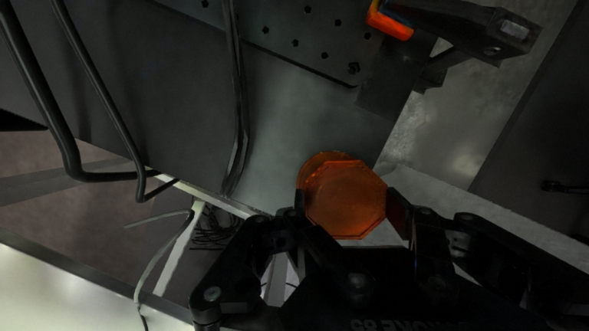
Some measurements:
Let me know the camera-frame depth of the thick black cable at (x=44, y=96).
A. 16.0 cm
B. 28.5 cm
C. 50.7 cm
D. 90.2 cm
A
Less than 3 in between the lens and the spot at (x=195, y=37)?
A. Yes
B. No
B
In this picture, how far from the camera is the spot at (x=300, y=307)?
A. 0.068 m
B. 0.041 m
A
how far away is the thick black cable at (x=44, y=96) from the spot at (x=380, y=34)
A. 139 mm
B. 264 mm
B
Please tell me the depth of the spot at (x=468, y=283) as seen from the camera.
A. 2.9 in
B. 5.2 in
A
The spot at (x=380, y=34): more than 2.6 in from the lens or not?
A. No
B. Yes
B
